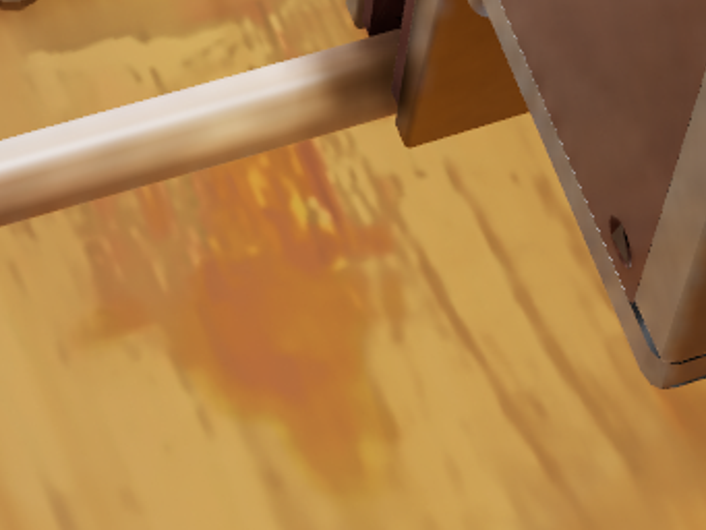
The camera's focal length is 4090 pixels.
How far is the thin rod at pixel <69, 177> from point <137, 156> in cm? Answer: 0.8 cm.
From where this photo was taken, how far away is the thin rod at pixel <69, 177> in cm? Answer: 43.8 cm.
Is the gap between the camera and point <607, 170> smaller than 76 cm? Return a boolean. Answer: True
